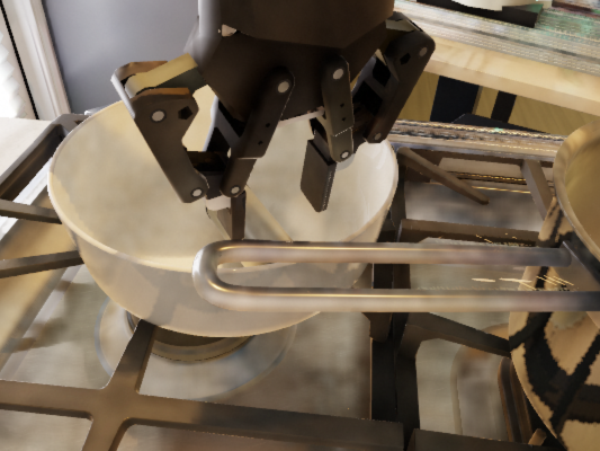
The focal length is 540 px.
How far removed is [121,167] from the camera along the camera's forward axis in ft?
1.111

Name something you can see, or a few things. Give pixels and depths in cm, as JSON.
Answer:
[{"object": "pot", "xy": [599, 316], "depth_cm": 18.3}]

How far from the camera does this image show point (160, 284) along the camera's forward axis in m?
0.230

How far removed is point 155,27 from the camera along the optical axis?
5.341ft

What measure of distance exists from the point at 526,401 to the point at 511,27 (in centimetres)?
58.3

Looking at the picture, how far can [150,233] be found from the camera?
0.333 m

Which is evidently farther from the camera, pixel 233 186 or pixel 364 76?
pixel 364 76

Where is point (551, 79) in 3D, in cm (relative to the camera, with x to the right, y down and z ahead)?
(32.9, -19.1, 69.7)

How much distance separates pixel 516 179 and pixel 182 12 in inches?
54.32

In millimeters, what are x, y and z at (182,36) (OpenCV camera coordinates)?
(-352, -567, 1635)

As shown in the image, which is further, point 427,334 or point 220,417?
point 427,334

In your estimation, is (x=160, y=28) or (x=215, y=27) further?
(x=160, y=28)

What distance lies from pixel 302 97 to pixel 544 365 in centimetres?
15.1

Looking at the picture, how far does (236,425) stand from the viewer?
9.50 inches

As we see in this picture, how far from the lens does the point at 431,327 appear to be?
11.30 inches

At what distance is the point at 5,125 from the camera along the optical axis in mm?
516

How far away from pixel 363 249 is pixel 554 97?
2.029ft

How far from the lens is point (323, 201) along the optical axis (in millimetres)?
293
